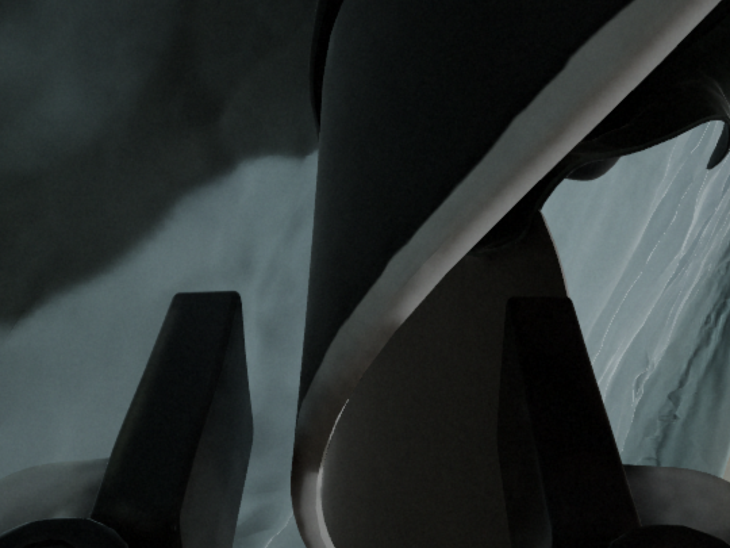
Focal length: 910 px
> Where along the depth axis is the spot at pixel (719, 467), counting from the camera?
127.8cm.
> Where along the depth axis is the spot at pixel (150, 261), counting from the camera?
21.5cm.
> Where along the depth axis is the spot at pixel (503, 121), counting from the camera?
8.2cm.
